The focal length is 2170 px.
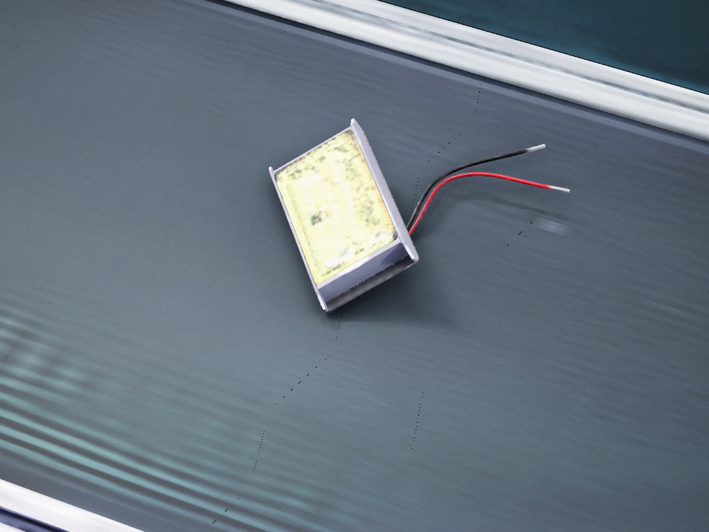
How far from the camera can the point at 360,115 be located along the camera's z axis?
128.2cm

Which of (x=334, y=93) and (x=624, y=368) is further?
(x=334, y=93)

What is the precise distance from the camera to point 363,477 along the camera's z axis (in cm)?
107.9

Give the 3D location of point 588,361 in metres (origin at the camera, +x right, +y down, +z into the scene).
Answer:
(0.123, 0.051, 1.142)

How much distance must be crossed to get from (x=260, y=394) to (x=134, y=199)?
165 mm

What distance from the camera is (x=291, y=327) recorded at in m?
1.15

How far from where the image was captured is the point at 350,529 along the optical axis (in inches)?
41.52

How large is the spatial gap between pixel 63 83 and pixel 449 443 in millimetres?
356

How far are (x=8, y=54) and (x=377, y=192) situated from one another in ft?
0.91

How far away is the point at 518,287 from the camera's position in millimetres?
1181

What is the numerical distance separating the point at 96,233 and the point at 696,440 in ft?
1.14

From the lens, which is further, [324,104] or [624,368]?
[324,104]

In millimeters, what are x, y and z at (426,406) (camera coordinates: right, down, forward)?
(37, 72, 1115)

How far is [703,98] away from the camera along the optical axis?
1.30m

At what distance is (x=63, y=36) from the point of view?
1326mm

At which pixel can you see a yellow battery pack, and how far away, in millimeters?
[356, 246], 1156 millimeters

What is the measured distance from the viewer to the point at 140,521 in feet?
3.46

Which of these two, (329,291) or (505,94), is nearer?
(329,291)
